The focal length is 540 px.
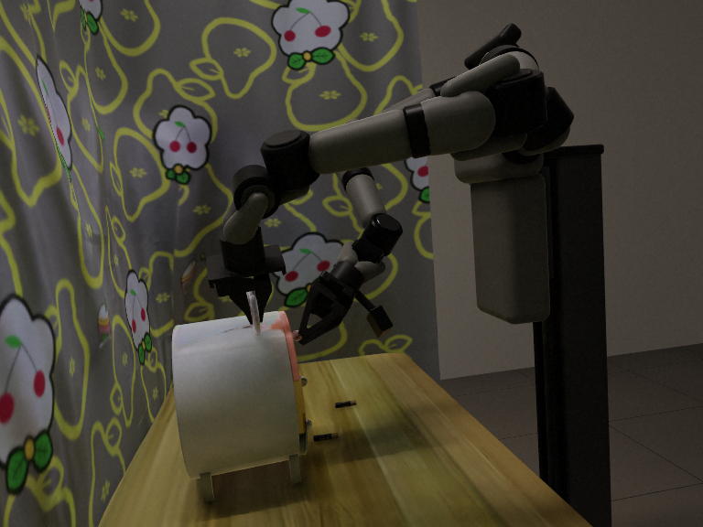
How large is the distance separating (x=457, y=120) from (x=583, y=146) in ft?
1.79

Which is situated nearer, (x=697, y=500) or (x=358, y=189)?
(x=358, y=189)

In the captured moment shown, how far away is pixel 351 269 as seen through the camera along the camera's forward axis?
2.940 feet

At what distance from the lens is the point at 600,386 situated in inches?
43.74

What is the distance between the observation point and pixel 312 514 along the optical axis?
0.73 metres

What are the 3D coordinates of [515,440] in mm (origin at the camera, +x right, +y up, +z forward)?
(765, -824, 2513)

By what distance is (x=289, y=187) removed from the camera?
0.67 meters

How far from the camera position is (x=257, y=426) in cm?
75.1

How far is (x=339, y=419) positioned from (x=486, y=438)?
0.28 metres

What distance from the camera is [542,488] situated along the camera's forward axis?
0.75 metres

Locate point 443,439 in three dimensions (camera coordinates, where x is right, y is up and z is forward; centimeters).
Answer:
(15.7, -30.1, 92.3)

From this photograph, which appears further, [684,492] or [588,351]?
[684,492]

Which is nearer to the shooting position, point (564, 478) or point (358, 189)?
point (358, 189)

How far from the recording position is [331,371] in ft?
4.44

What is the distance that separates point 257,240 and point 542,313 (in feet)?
1.98

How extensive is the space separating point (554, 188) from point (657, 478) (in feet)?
5.36

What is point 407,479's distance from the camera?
80.0 centimetres
